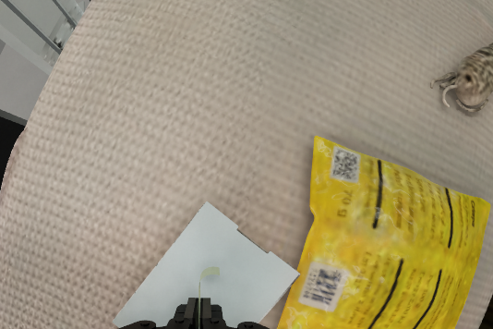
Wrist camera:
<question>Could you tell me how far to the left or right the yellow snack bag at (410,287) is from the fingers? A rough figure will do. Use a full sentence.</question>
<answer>The lateral offset of the yellow snack bag at (410,287) from the gripper fingertips is 18 cm right.</answer>
